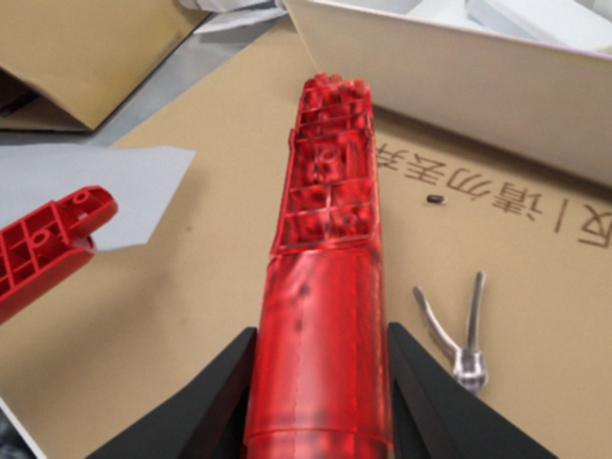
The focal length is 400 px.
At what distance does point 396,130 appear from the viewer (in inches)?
10.63

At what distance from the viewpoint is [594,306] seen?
0.169 metres

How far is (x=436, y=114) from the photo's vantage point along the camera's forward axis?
0.247 m

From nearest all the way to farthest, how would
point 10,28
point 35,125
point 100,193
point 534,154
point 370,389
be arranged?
point 370,389 < point 100,193 < point 534,154 < point 10,28 < point 35,125

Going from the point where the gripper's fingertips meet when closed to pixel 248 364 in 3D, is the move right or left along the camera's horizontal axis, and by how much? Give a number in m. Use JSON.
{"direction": "left", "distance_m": 0.018}

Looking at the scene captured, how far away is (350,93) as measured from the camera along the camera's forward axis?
6.71 inches

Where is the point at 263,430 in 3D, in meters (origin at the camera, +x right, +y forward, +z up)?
(-0.009, 0.086, -0.043)

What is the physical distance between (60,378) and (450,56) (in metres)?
0.251

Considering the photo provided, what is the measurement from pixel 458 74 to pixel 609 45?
119 mm

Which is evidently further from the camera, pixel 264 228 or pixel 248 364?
pixel 264 228

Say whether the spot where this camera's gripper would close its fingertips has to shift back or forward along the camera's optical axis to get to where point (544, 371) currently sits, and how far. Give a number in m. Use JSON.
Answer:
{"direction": "forward", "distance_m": 0.045}

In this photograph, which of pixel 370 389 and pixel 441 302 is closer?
pixel 370 389

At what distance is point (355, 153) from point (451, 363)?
9.7 centimetres

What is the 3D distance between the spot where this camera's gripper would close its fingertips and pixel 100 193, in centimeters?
11.7

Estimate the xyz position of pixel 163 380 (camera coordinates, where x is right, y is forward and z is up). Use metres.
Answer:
(-0.065, 0.190, -0.069)

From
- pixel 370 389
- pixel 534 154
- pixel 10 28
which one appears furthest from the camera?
pixel 10 28

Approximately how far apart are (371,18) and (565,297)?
0.174 m

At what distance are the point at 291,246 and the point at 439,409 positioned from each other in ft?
0.241

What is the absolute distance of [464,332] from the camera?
174 mm

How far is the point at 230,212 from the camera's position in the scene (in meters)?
0.251

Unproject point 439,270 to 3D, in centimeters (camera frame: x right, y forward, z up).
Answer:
(6.6, 19.6, -2.0)

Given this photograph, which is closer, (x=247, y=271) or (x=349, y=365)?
(x=349, y=365)

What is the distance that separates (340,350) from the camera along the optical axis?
0.092 meters

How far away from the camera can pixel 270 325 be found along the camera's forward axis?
102 millimetres

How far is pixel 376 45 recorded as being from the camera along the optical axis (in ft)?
0.773

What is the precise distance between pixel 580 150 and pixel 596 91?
0.038 meters

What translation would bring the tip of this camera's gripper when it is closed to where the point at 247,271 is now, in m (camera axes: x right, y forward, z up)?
(-0.036, 0.108, 0.009)
